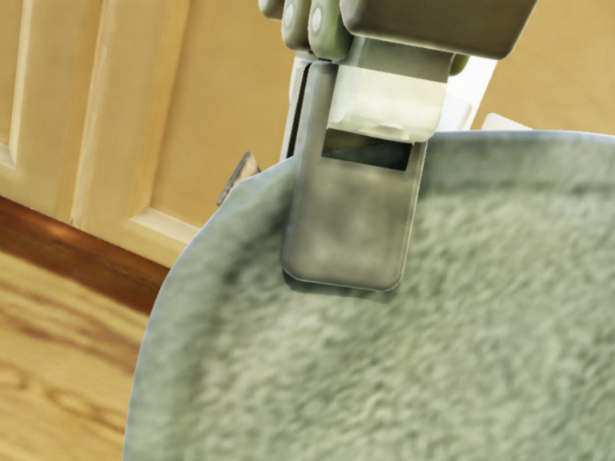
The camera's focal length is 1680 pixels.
Query: Say the depth of the surface at (211, 140).
Result: Around 1.213 m
Query: Which is nearer to us in this shot, the surface at (118, 156) or the surface at (530, 306)?
Result: The surface at (530, 306)
Query: which one is more distant the surface at (492, 262) or the surface at (122, 74)
Result: The surface at (122, 74)
Query: Estimate the true distance between the surface at (122, 74) and the surface at (492, 262).
Result: Around 0.900 m
Query: In this image, which is closer: the surface at (422, 131) or the surface at (231, 172)?
Result: The surface at (422, 131)
Query: I need the actual distance from the surface at (422, 131) to the surface at (530, 306), not the on-screen one.
Result: Around 0.045 m
